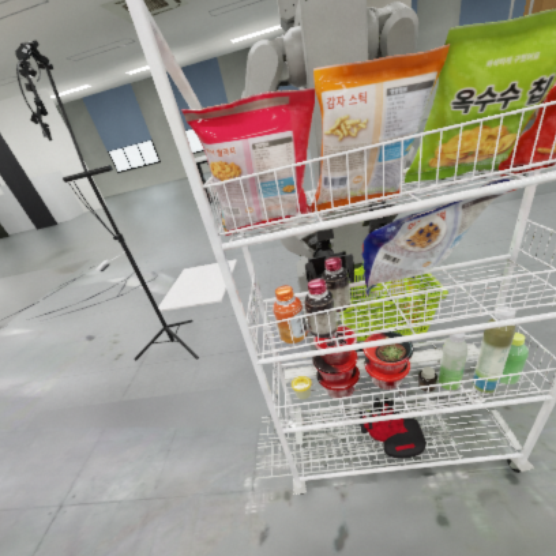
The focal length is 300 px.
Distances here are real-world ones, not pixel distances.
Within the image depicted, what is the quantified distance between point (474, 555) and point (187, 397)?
1.25m

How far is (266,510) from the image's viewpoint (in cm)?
89.1

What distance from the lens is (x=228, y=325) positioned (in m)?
1.96

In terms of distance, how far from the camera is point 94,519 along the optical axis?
0.96 meters

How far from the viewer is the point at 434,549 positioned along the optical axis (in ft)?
2.38

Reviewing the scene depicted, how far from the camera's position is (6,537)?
965 mm

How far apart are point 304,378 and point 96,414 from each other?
127.8 cm

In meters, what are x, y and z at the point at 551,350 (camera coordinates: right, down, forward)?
(1.177, 0.341, 1.260)

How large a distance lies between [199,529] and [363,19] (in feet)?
5.45

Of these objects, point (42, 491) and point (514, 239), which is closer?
point (514, 239)

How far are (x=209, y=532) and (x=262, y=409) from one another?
1.641 ft

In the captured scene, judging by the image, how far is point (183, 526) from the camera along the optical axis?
0.89 meters

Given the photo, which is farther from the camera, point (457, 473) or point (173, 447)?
point (173, 447)

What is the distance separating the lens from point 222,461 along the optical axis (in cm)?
108.2

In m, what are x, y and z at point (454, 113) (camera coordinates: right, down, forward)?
(0.250, -0.221, 0.467)

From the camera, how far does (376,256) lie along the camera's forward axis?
0.62m

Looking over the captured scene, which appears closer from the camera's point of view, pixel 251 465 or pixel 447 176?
pixel 447 176
